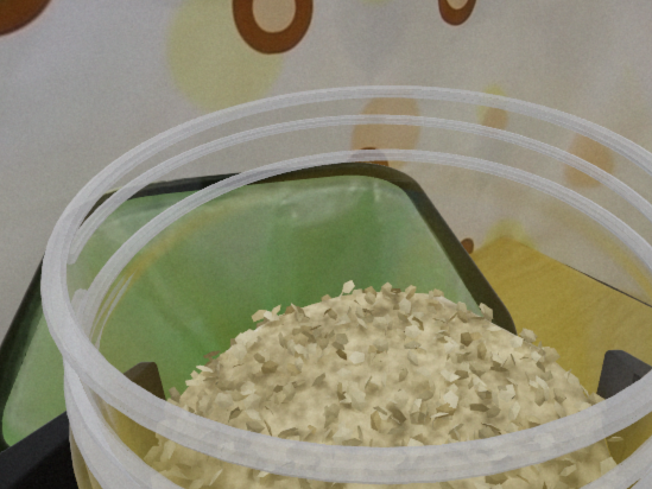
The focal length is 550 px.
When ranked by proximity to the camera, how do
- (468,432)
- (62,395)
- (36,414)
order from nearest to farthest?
(468,432) < (36,414) < (62,395)

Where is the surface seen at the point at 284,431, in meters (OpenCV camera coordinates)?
(-0.007, 0.032, 0.098)

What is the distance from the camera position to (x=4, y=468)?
0.241 feet

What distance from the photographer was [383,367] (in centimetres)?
10.9

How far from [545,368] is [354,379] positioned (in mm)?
37

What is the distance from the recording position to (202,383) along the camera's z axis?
4.33 inches

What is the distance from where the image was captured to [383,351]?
11.3 cm

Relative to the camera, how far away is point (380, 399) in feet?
0.339

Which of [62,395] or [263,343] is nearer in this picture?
[263,343]

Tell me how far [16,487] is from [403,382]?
6.3cm

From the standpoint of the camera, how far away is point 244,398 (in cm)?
10.6

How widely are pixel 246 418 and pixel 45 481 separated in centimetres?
3.4

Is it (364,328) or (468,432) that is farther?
(364,328)

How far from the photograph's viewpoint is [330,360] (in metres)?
0.112

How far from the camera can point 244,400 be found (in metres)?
0.102

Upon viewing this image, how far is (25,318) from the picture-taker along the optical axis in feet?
0.870

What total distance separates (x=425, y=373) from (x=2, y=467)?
67 millimetres

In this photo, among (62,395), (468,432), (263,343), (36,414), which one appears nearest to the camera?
(468,432)

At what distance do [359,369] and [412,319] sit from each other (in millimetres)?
17

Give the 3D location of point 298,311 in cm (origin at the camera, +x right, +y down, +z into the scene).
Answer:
(-0.6, 1.5, 12.4)

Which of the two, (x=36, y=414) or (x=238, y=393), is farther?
(x=36, y=414)

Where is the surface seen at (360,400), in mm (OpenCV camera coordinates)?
(6, 28, 100)

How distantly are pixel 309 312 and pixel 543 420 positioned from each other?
0.172 feet
